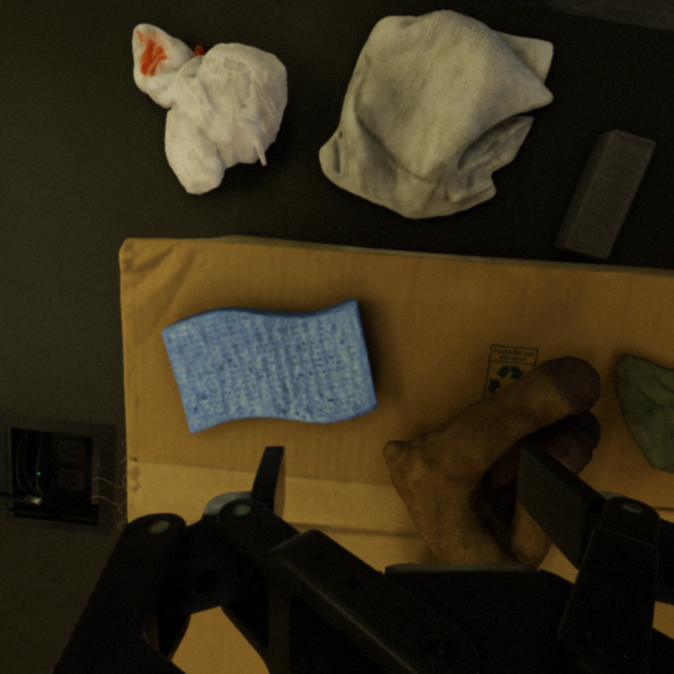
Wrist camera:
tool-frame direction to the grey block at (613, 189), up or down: up
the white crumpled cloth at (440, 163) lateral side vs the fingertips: right
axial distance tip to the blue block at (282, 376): 7.5 centimetres
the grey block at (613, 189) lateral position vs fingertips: right: 28.6 centimetres
